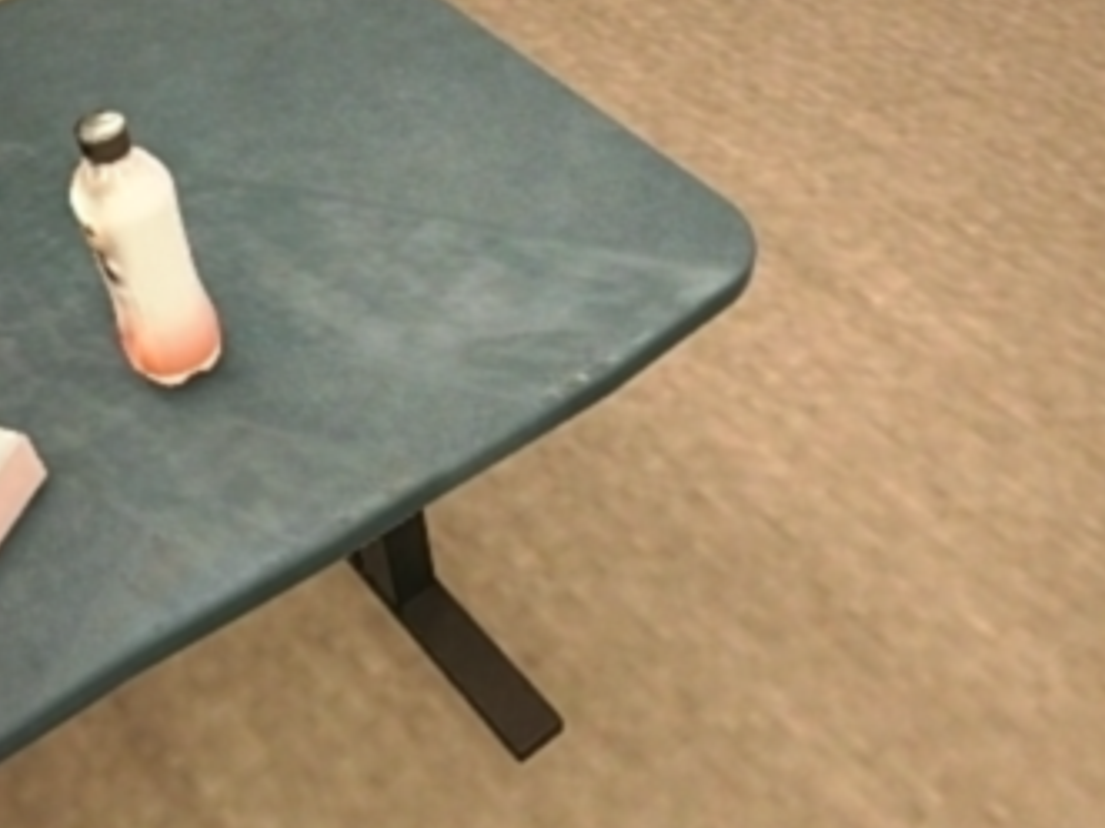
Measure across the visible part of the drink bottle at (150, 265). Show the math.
True span ≈ 5.5 cm
Edges: (107, 280), (189, 252)
Span in the image = √((189 − 107)² + (280 − 252)²) = 87 px
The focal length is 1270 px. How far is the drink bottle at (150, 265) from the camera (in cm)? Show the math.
Depth = focal length × true span / span in the image = 1270 × 5.5 / 87 = 80.3 cm
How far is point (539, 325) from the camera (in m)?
0.935
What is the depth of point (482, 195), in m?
1.032
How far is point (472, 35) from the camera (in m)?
1.179
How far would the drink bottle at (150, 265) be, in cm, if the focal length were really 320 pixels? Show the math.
Depth = focal length × true span / span in the image = 320 × 5.5 / 87 = 20.2 cm
